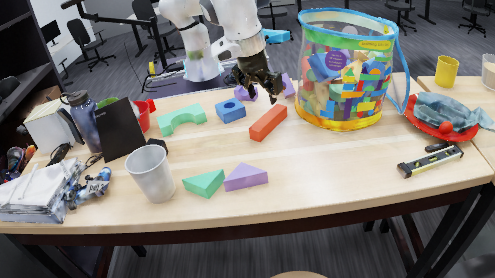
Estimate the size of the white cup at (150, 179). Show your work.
Real span ≈ 14.2 cm
Endpoints: (141, 147), (157, 203)
Apparent span = sqrt((157 - 141)^2 + (203 - 147)^2) = 58 px
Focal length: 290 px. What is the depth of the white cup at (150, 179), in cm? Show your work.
Distance = focal length * real span / apparent span = 290 * 14.2 / 58 = 71.0 cm
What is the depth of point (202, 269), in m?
1.66
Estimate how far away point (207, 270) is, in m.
1.65
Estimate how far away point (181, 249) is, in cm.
179.4
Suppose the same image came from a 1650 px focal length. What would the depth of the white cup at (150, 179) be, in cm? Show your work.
Distance = focal length * real span / apparent span = 1650 * 14.2 / 58 = 404.0 cm
